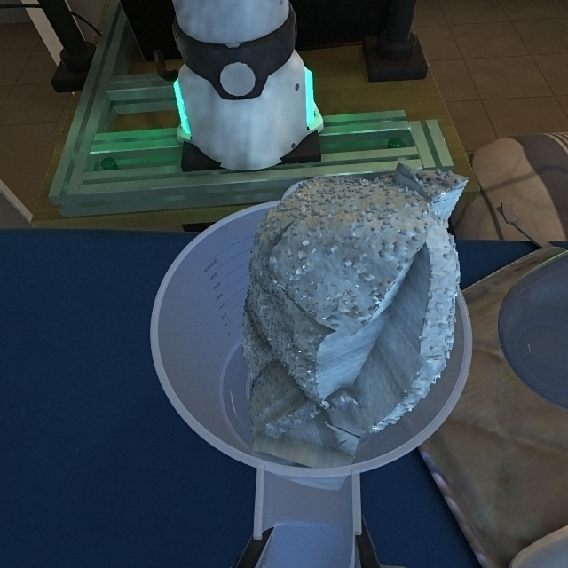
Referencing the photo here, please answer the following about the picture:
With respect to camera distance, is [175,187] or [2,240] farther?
[175,187]

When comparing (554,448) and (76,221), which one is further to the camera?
(76,221)

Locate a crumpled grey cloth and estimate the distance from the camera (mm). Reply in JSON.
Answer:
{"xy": [347, 261], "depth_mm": 124}

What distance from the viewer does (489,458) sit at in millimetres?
245

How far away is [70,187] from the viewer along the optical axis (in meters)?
0.479

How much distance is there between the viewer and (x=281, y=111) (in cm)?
43.9

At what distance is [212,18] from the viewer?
0.345 meters

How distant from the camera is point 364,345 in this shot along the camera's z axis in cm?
14.5

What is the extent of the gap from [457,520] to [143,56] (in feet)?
2.507

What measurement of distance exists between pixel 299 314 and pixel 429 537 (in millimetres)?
184

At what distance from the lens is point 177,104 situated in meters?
0.598

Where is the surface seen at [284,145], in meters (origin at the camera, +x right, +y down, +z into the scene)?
(0.001, -0.164, 0.470)

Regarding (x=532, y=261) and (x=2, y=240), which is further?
(x=2, y=240)

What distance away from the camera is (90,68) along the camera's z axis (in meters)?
0.605

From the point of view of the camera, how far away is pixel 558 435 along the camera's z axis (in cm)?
25.2

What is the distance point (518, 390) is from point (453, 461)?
69 millimetres

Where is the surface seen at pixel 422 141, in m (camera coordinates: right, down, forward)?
(0.173, -0.177, 0.491)

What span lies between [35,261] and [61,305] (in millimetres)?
57
